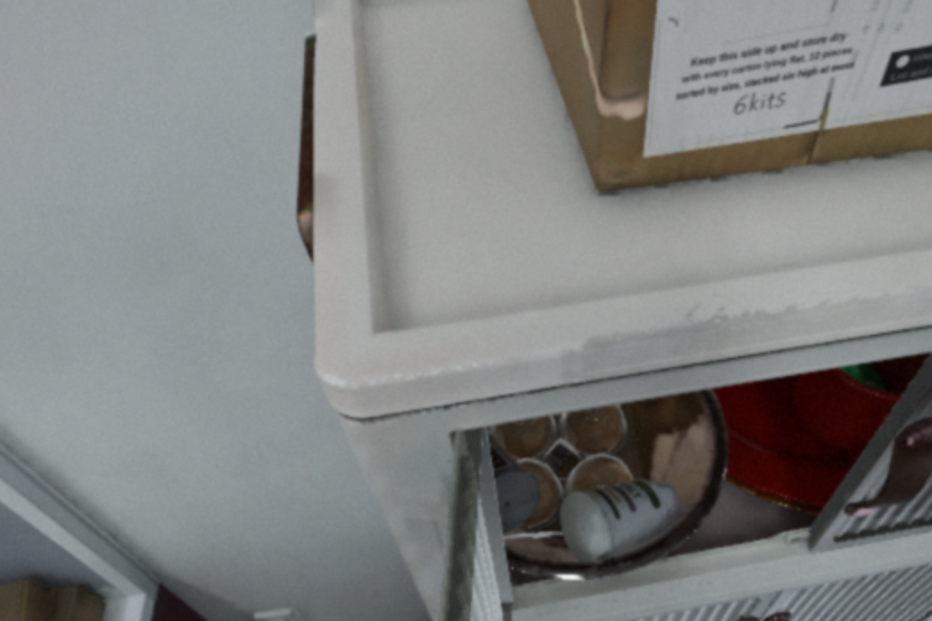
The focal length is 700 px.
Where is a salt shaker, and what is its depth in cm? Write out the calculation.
Location: (628, 518)
Edges: (562, 530), (681, 508)
Size in pixels = sqrt((681 - 562)**2 + (530 - 508)**2) = 121 px
Actual size ~ 7.4 cm
Distance from the camera = focal length * actual size / size in pixels = 700 * 7.4 / 121 = 42.8 cm
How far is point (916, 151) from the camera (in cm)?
29.8
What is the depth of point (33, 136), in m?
0.496
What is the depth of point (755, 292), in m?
0.236
